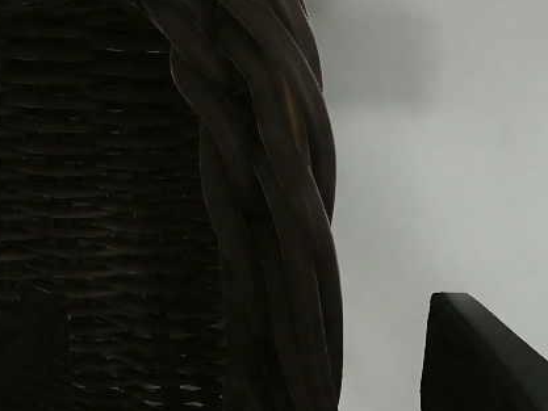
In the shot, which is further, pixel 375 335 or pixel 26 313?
pixel 375 335

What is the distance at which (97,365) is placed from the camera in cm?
21.9

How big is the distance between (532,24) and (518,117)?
0.074 ft

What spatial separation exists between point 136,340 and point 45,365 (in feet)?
0.342

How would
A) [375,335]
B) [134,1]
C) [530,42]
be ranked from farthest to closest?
[375,335], [530,42], [134,1]

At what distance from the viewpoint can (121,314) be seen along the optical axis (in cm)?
21.4

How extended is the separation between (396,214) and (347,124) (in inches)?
1.09

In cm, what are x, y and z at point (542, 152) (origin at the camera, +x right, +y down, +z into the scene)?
(6.7, -1.3, 19.9)

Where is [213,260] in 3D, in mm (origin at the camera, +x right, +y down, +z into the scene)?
(-15, 14, 200)

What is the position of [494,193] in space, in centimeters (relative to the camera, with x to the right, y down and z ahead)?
(5.7, -0.3, 20.5)

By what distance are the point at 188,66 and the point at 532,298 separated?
15.1 cm

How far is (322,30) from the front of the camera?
0.201 metres

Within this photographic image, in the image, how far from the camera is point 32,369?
10.4 centimetres

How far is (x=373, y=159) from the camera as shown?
209mm

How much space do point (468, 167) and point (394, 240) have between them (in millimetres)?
28

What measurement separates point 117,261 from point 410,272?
0.259 ft

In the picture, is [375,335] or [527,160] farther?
[375,335]

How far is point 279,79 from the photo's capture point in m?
0.088

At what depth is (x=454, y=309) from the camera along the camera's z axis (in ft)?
0.371

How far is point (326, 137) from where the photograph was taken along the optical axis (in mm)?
91

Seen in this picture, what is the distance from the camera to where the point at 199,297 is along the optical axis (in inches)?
8.10

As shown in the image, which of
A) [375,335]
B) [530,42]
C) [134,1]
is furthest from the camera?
[375,335]

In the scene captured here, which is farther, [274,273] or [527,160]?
[527,160]
